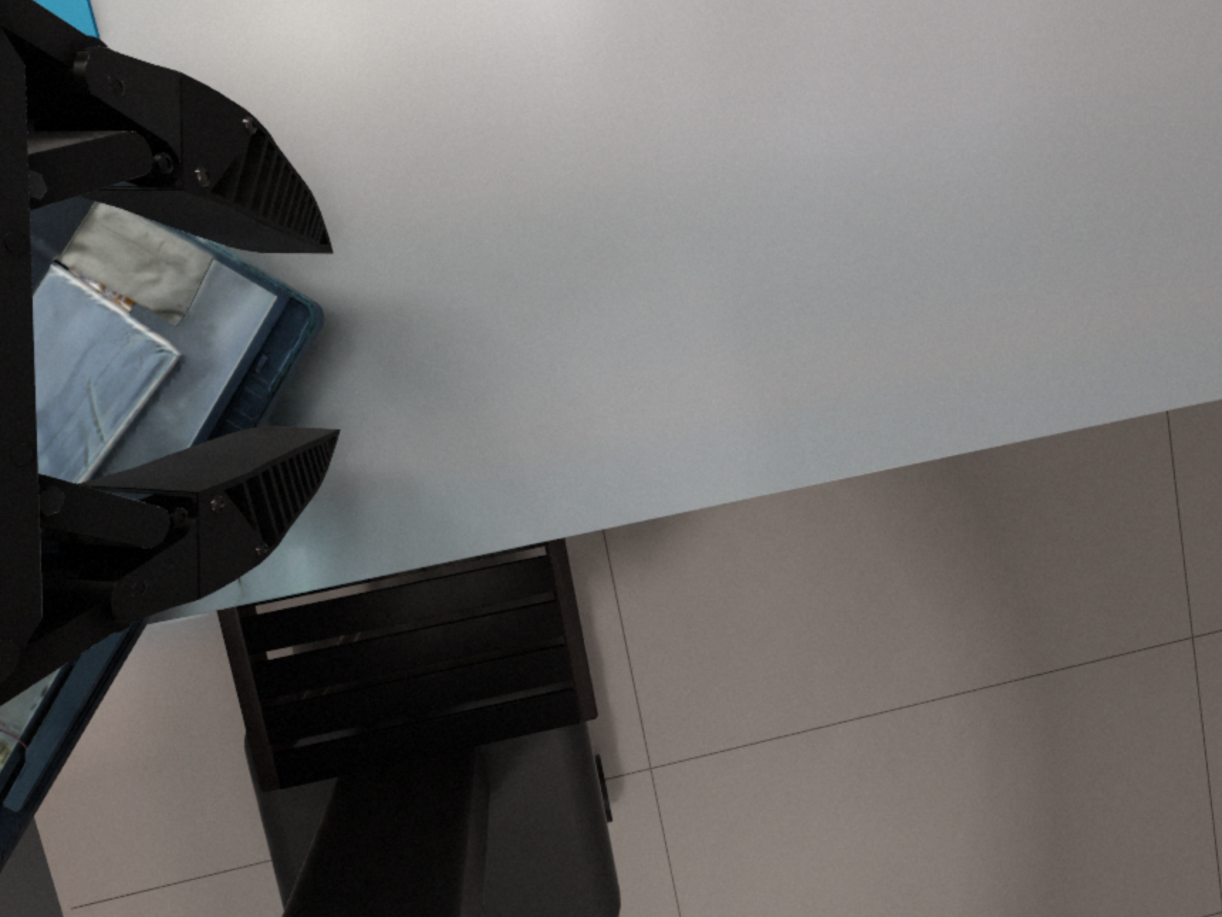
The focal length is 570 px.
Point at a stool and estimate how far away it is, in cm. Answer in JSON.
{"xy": [266, 678], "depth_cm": 56.5}
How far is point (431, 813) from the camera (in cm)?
62.3
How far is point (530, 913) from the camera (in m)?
0.81
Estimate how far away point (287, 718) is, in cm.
56.9
